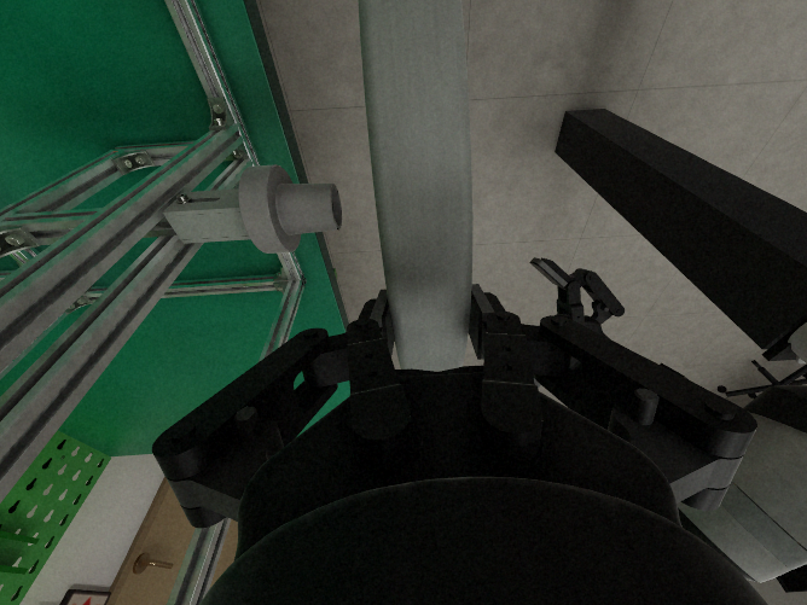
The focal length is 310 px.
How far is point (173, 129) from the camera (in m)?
0.364
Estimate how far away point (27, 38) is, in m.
0.303
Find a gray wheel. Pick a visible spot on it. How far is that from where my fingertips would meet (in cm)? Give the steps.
Where the fingertips would meet: pixel (430, 308), depth ~ 15.7 cm
Gray wheel: pixel (394, 13), depth ~ 10.2 cm
Ahead = object depth - fingertip depth = 10.2 - 15.7 = -5.5 cm
Right of the fingertips ~ -1.5 cm
Down from the fingertips ~ -9.9 cm
Distance = sqrt(ahead**2 + right**2 + down**2) = sqrt((-5.5)**2 + (-1.5)**2 + (-9.9)**2) = 11.4 cm
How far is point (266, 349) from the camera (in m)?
0.404
